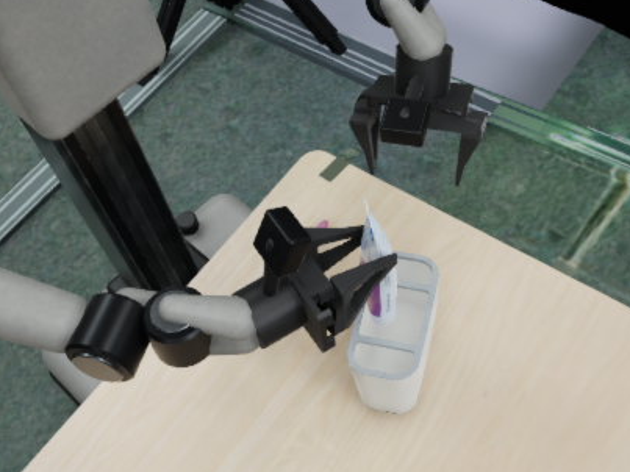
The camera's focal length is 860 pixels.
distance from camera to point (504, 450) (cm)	95
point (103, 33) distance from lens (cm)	86
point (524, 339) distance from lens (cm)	102
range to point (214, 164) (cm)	198
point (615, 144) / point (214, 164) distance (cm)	89
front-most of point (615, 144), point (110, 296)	point (110, 296)
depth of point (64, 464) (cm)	101
